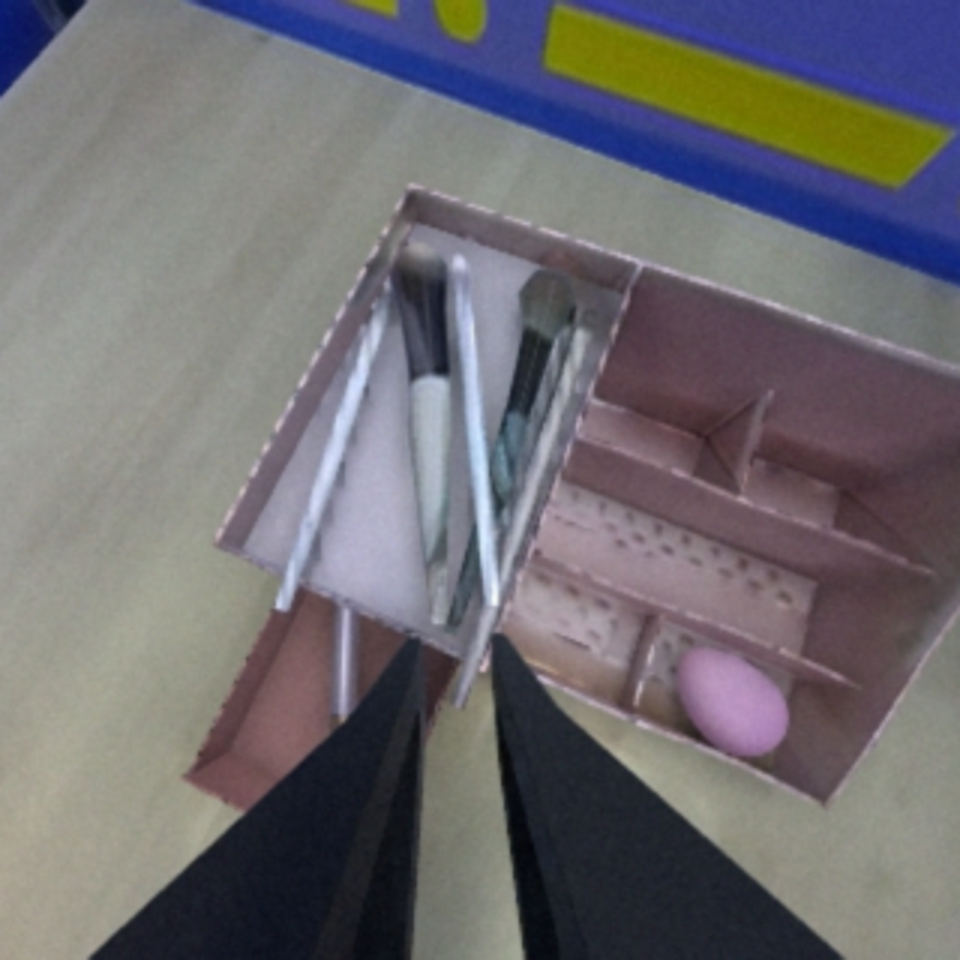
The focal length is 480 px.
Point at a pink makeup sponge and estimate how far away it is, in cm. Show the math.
Position in the image: (751, 712)
Edge pixels: (699, 730), (758, 670)
Size in the image = √((758 - 699)² + (730 - 670)²) = 84 px
Actual size ≈ 3.9 cm
Distance from the camera = focal length · actual size / size in the image = 480 · 3.9 / 84 = 22.3 cm
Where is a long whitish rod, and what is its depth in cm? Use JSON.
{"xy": [475, 439], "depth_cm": 17.3}
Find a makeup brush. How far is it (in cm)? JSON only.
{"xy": [424, 268], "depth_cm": 18.7}
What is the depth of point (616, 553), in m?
0.269
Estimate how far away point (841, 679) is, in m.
0.210
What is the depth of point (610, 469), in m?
0.236
